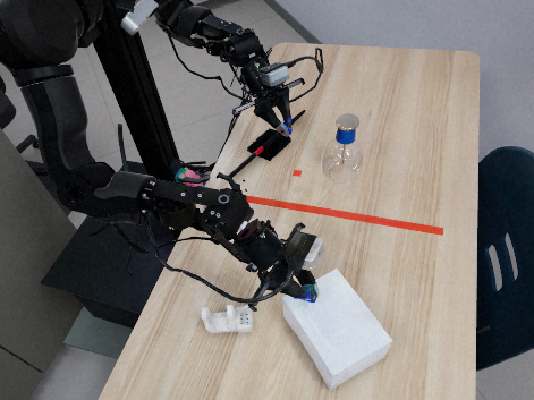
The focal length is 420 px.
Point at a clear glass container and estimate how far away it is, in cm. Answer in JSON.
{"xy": [336, 161], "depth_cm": 89.6}
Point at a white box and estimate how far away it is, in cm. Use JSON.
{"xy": [340, 350], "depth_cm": 65.3}
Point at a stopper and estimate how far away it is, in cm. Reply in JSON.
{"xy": [349, 126], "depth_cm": 83.9}
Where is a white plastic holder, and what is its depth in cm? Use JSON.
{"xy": [242, 322], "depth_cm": 78.1}
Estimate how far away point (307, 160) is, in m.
1.02
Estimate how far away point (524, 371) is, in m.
1.34
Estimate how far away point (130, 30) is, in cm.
68.0
